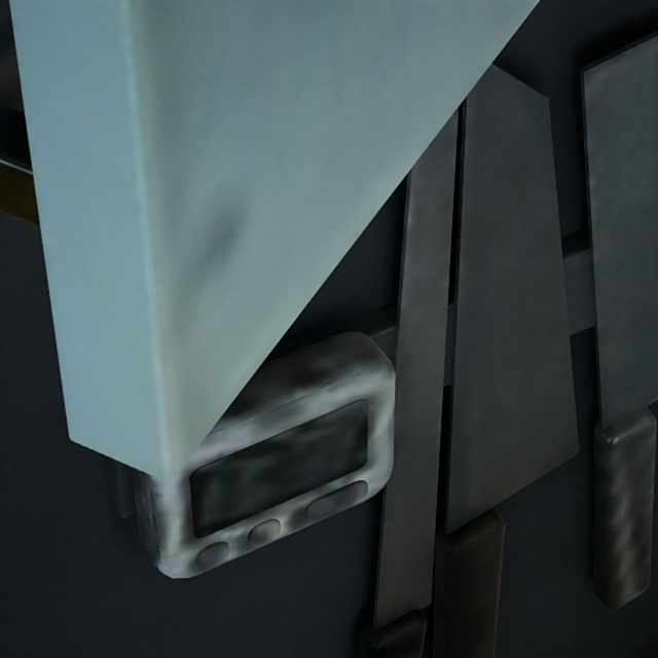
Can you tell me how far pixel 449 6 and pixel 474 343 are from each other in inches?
12.79

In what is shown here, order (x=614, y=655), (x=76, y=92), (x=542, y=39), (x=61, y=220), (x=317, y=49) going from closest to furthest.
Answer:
(x=76, y=92) < (x=61, y=220) < (x=317, y=49) < (x=542, y=39) < (x=614, y=655)

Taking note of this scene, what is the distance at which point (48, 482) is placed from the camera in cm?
66.3

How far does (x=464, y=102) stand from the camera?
626mm

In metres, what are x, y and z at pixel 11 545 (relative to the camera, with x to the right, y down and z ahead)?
(-0.095, 0.065, 0.674)

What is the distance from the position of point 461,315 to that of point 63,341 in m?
0.36

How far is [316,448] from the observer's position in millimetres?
666

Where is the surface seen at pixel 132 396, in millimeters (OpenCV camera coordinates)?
(-30, 10, 336)

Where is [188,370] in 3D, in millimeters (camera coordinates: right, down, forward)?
(-21, 6, 338)

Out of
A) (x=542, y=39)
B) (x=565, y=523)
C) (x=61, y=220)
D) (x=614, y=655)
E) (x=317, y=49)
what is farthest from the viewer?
(x=614, y=655)

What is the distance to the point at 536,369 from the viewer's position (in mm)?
728

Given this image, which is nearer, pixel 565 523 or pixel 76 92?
pixel 76 92

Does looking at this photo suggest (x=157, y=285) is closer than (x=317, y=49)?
Yes

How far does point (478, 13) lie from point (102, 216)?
112mm

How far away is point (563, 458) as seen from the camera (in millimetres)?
771

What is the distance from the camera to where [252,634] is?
76.9 cm

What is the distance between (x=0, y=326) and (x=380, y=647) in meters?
0.23

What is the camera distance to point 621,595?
0.84 m

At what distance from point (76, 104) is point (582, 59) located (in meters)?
0.38

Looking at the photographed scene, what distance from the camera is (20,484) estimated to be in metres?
0.66

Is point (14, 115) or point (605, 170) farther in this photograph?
point (605, 170)

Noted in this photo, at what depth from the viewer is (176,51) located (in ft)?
0.97

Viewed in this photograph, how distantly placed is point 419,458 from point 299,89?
399 millimetres
